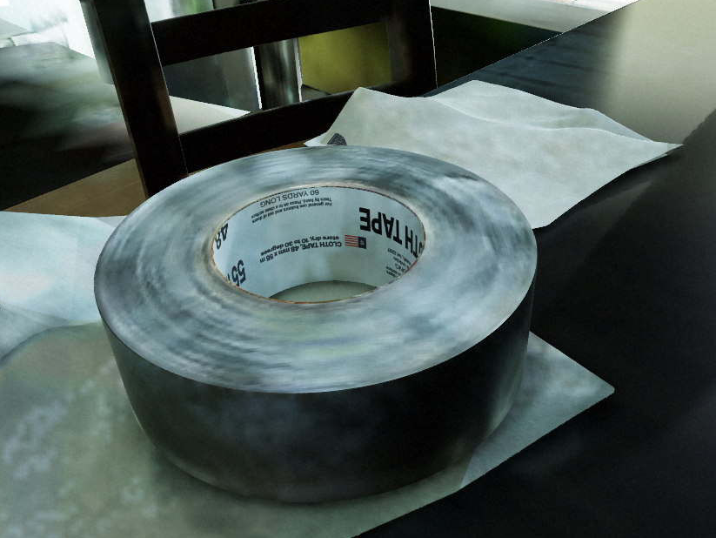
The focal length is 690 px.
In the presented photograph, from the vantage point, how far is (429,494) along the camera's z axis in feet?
0.70

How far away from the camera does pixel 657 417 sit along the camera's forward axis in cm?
23.7

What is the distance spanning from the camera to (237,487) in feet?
0.70

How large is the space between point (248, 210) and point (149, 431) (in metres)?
0.09

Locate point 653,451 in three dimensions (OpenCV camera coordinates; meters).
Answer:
(0.097, 0.060, 0.225)

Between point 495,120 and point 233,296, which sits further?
point 495,120

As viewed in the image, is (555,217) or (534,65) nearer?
(555,217)

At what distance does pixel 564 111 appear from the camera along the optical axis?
1.420ft

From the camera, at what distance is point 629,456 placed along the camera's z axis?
22.4cm

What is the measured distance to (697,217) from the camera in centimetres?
34.0

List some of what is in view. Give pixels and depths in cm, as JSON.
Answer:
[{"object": "tape roll", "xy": [297, 372], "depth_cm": 19.2}]

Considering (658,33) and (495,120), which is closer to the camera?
(495,120)

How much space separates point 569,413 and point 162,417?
0.13 m

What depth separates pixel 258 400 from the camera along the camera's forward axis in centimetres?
18.8

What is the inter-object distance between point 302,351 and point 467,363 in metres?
0.05

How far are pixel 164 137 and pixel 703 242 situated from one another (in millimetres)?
626

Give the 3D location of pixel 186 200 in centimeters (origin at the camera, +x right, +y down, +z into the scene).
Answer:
(-6.8, -2.7, 27.5)

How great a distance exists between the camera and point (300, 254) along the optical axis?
11.67 inches
